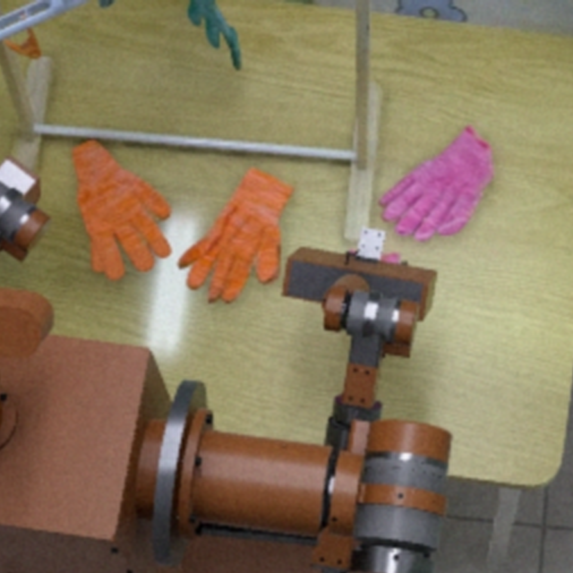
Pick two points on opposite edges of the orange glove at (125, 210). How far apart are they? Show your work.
Actual size: about 15.1 cm
Endpoints: (114, 160), (138, 271)
Size in the image = sqrt((138 - 114)^2 + (271 - 160)^2) = 114 px
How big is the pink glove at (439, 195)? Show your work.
Actual size: about 16.0 cm
Endpoints: (397, 233), (491, 151)
Size in the image = sqrt((491 - 397)^2 + (233 - 151)^2) = 125 px
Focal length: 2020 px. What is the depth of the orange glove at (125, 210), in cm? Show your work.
Depth = focal length * actual size / size in the image = 2020 * 15.1 / 114 = 267.6 cm
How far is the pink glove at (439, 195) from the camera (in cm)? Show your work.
Depth = focal length * actual size / size in the image = 2020 * 16.0 / 125 = 258.6 cm
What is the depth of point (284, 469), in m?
1.752
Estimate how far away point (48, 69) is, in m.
2.603
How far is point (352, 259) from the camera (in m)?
2.249
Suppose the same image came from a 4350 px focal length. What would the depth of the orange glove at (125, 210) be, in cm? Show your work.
Depth = focal length * actual size / size in the image = 4350 * 15.1 / 114 = 576.2 cm
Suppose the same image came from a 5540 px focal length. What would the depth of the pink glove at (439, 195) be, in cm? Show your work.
Depth = focal length * actual size / size in the image = 5540 * 16.0 / 125 = 709.1 cm
